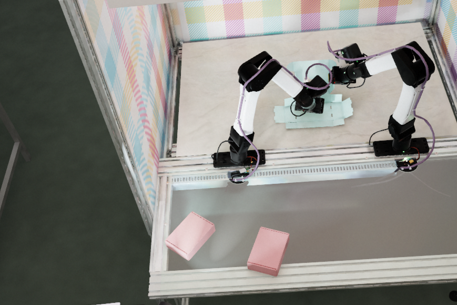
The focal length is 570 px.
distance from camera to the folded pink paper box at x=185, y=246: 6 ft
